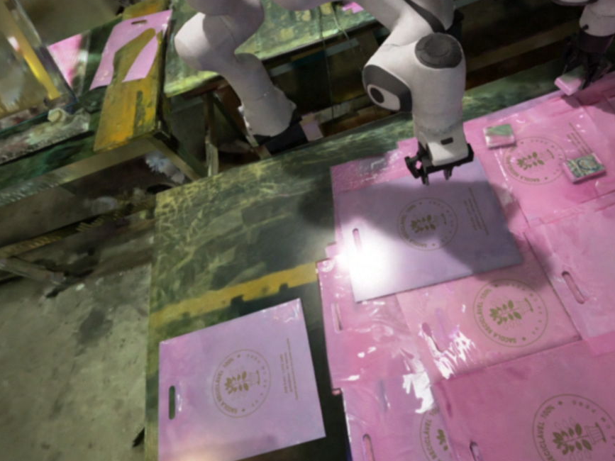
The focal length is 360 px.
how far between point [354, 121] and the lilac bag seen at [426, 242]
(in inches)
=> ~59.5 inches
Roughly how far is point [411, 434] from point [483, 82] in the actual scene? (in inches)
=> ~80.2 inches
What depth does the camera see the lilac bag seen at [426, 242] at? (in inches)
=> ~34.8 inches
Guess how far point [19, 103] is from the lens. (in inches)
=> ~62.6 inches
